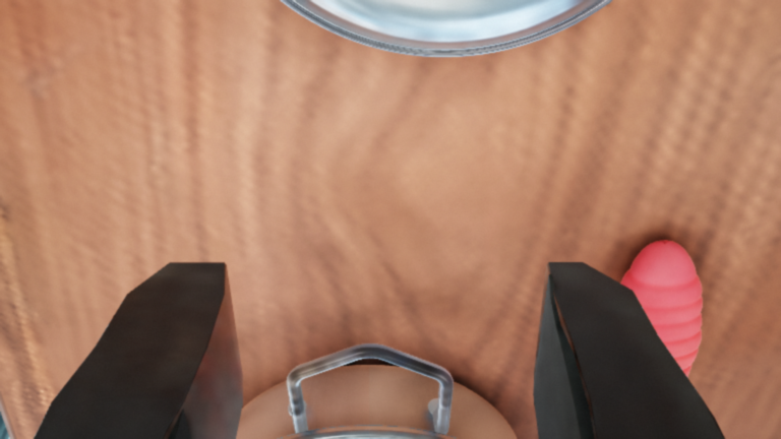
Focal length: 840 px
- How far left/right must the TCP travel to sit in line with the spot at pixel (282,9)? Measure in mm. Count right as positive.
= -20
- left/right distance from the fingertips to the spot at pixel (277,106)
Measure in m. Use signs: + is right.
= -0.023
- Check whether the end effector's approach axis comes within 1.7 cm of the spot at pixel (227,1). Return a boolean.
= False
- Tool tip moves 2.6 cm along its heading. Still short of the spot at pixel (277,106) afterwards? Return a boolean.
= True
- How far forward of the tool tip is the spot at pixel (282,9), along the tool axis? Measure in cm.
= 6.1
